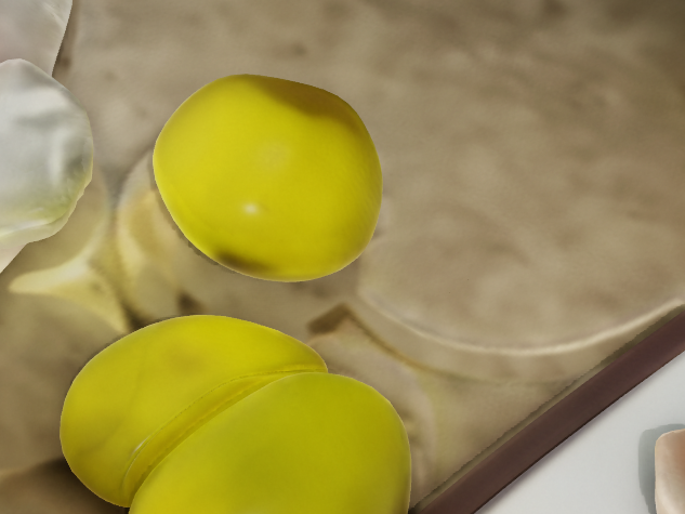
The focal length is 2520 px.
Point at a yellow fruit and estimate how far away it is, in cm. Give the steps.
Position in the image: (264, 168)
Edges: (152, 155), (381, 201)
Apparent size = sqrt((381 - 152)^2 + (201 - 155)^2) = 234 px
Physical size: about 4.7 cm
Depth = focal length * physical size / apparent size = 2520 * 4.7 / 234 = 50.6 cm
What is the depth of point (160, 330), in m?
0.487
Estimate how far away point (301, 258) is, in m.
0.496
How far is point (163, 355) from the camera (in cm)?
47.8
